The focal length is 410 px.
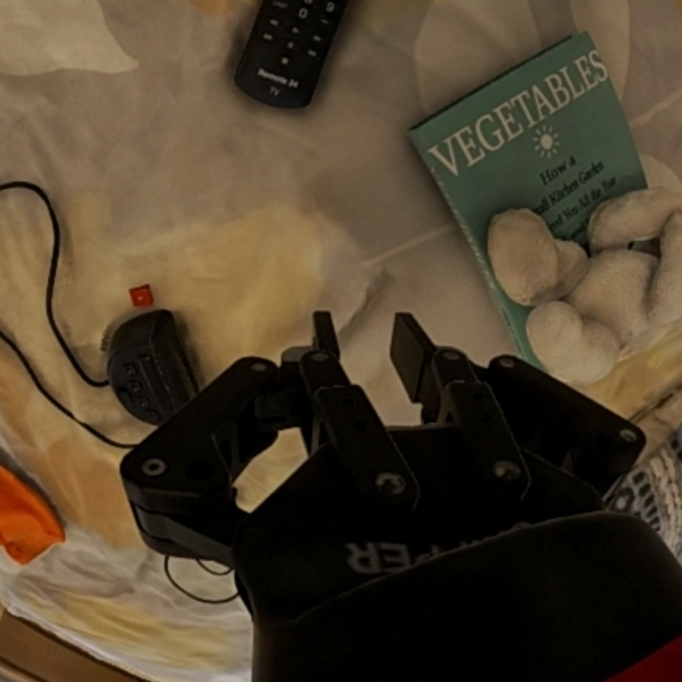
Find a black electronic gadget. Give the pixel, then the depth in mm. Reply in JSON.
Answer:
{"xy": [145, 400], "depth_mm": 288}

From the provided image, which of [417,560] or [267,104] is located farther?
[267,104]

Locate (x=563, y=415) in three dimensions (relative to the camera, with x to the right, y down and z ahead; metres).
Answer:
(0.066, 0.023, 0.108)

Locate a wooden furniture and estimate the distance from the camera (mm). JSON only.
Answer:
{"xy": [6, 642], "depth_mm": 941}

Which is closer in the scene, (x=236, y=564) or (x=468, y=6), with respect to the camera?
(x=236, y=564)

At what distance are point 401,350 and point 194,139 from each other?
17.4 cm

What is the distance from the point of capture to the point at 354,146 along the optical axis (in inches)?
9.21

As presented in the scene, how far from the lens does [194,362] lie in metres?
0.320

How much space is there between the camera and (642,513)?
0.380 metres

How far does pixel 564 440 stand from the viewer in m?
0.119

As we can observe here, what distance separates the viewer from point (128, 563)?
45.8 centimetres

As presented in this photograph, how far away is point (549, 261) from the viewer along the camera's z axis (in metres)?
0.219

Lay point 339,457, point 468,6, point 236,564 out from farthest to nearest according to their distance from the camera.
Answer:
1. point 468,6
2. point 339,457
3. point 236,564

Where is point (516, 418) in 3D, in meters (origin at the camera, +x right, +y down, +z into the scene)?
(0.061, 0.028, 0.132)

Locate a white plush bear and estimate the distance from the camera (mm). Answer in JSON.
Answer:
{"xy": [612, 305], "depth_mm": 224}

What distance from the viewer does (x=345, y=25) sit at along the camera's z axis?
20.3cm

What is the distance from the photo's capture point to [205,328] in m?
0.297

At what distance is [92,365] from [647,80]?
0.553 m

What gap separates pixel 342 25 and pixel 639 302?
263 millimetres

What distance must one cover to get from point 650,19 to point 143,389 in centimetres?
54.7
